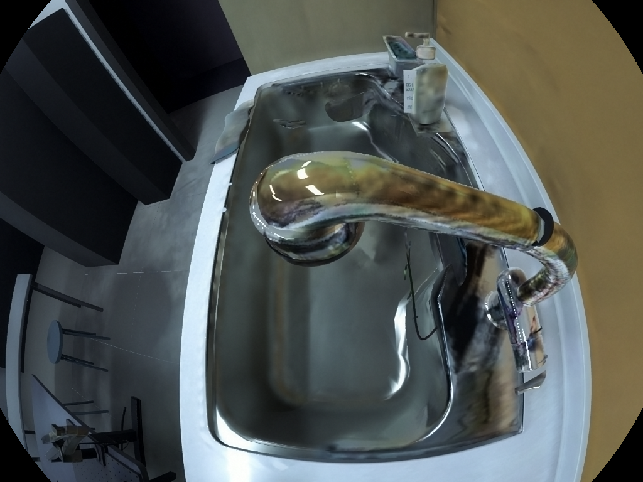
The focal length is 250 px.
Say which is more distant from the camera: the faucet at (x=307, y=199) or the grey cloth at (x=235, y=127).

The grey cloth.

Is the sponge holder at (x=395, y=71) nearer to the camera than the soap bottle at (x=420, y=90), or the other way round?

The soap bottle.

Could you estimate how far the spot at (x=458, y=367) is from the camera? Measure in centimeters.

26.9 cm.

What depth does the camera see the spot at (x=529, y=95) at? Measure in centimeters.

26.5 cm.

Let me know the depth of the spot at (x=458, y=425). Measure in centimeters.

23.3 cm.

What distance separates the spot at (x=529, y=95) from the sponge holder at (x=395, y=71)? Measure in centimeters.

37.6 cm.

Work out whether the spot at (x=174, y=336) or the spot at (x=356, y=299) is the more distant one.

The spot at (x=174, y=336).

